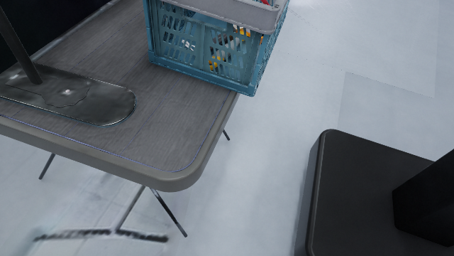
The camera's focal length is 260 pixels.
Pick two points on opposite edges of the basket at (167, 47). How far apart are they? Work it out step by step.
Real size ≈ 20.4 cm
Edge pixels: (148, 48), (273, 48)
Apparent size = 273 - 148 = 125 px
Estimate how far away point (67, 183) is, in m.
1.035
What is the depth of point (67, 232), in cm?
92.4
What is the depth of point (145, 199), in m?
1.031
